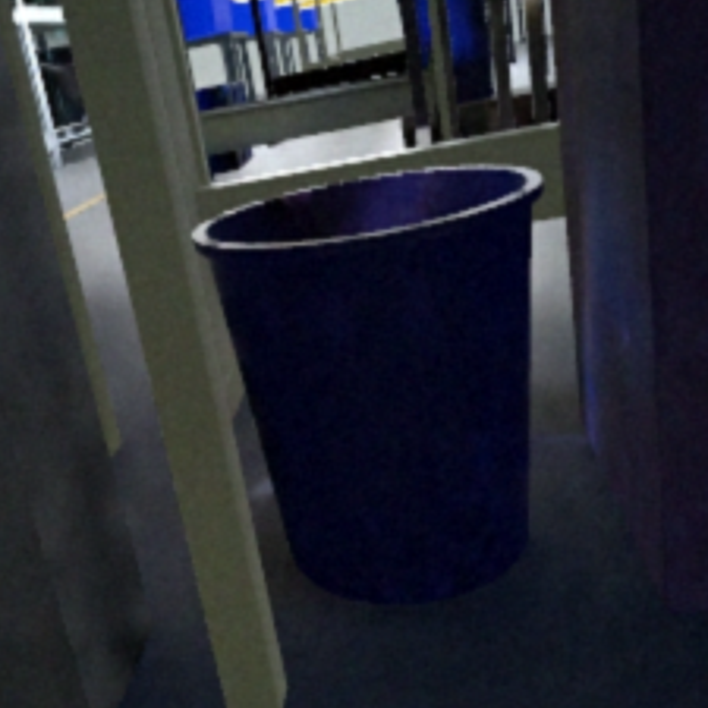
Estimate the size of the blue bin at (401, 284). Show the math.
Real size ≈ 36.2 cm
Edges: (368, 176), (368, 601)
Apparent size = 601 - 176 = 425 px
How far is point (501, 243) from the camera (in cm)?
61.8
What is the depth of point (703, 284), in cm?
55.1
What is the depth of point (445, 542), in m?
0.68
